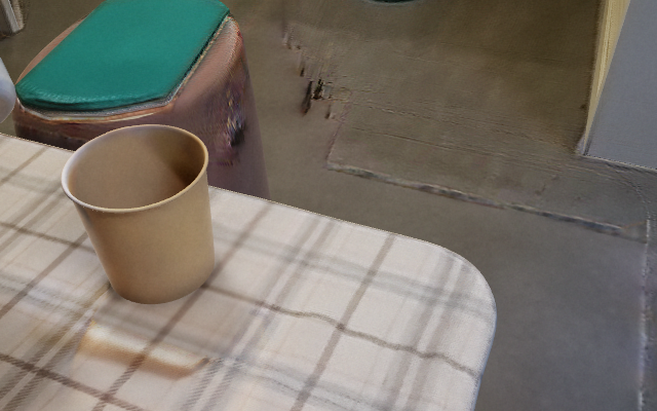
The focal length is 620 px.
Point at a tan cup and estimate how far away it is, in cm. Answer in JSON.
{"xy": [162, 244], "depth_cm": 37.1}
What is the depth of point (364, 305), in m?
0.404
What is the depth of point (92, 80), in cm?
72.2
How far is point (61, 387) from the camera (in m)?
0.360
